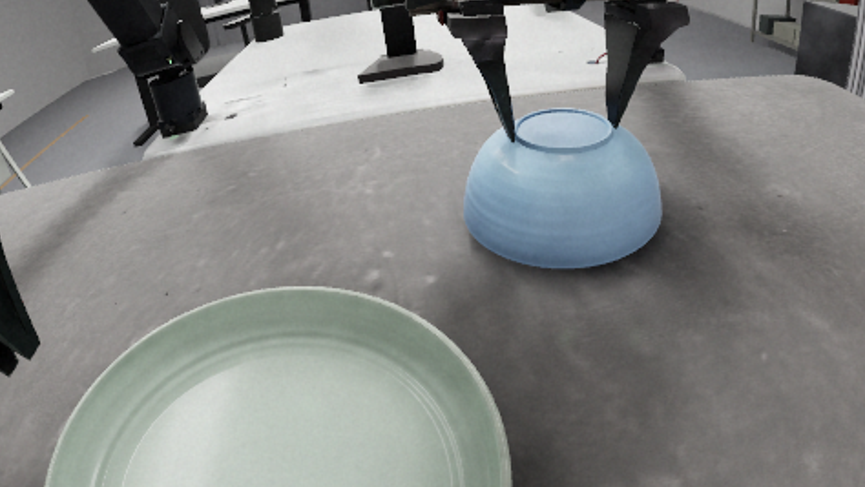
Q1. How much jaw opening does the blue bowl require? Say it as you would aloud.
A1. twelve centimetres

